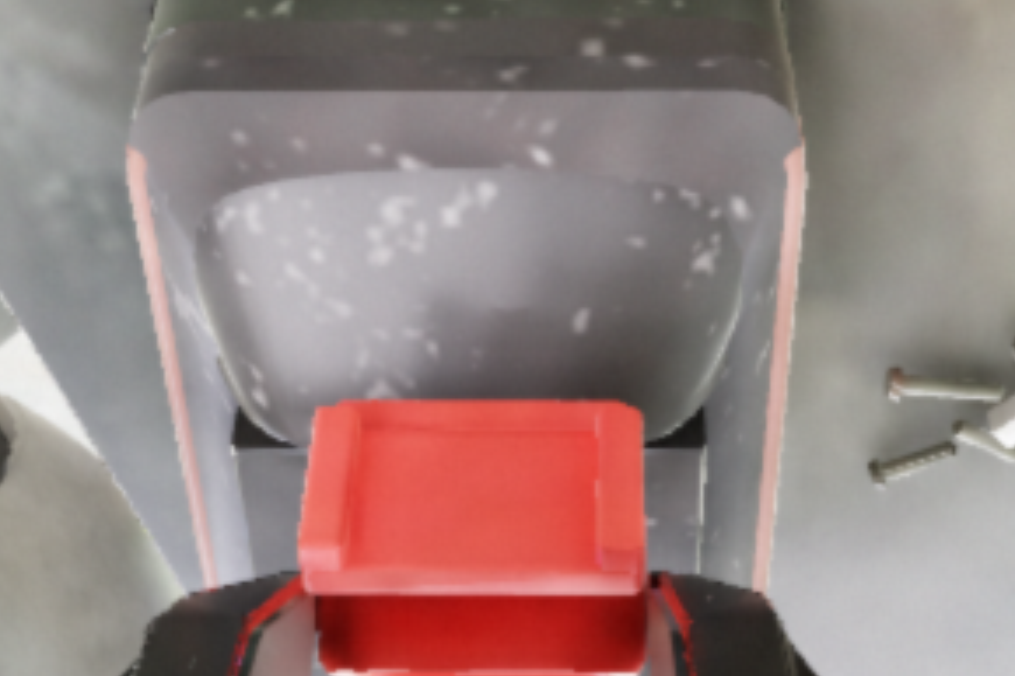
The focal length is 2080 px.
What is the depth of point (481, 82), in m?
0.206
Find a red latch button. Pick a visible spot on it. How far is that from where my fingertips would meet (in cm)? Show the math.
Where the fingertips would meet: pixel (482, 594), depth ≈ 18.7 cm
Red latch button: pixel (540, 555), depth ≈ 16.8 cm
Ahead = object depth − fingertip depth = 16.8 − 18.7 = -1.9 cm
Right of the fingertips ≈ 0.5 cm
Down from the fingertips ≈ -0.6 cm
Distance = √(ahead² + right² + down²) = √((-1.9)² + 0.5² + (-0.6)²) = 2.1 cm
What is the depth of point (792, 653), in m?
0.163
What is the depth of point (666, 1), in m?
0.217
